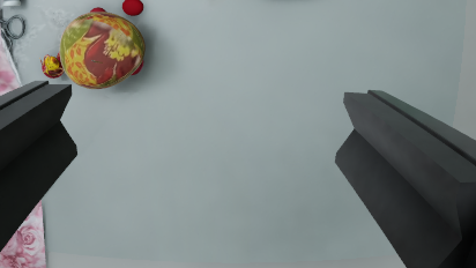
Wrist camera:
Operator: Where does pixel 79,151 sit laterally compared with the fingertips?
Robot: Left 146 mm.
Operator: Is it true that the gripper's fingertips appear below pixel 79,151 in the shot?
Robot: No.
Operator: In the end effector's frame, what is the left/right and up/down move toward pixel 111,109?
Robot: Left 105 mm, then down 69 mm.
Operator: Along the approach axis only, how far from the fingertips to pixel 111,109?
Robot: 250 mm.
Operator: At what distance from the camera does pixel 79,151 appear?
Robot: 380 mm.
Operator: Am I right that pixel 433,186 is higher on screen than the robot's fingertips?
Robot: No.
